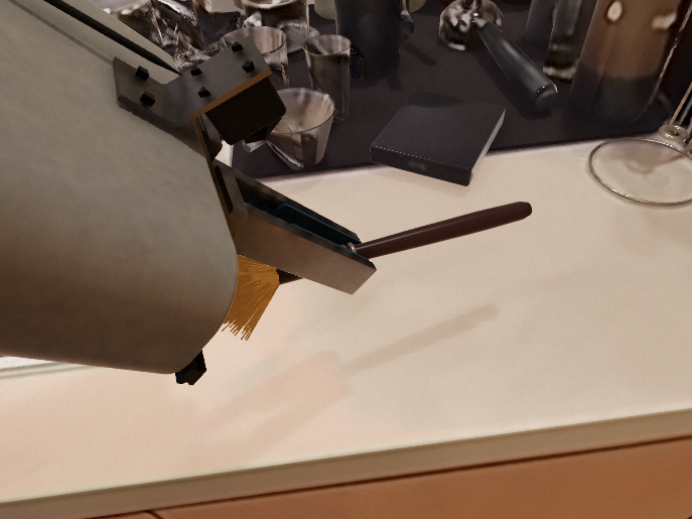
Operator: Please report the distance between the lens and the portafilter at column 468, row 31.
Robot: 52.9cm
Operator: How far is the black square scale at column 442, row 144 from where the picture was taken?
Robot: 39.4cm
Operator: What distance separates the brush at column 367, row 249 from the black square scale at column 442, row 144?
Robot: 18.8cm
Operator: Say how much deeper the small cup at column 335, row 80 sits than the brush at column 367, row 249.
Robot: 18.2cm
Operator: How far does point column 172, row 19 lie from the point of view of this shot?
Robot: 46.7cm
